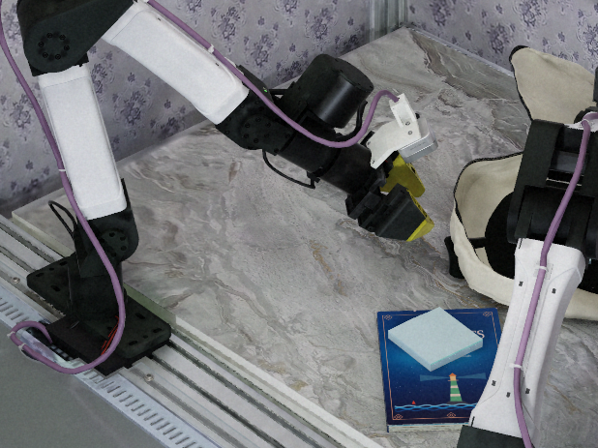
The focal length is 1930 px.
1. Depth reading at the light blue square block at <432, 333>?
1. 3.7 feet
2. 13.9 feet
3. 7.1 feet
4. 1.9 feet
3
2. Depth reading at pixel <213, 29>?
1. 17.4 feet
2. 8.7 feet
2
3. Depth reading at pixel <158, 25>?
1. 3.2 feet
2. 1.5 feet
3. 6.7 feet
3
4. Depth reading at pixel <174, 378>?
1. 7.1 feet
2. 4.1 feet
1
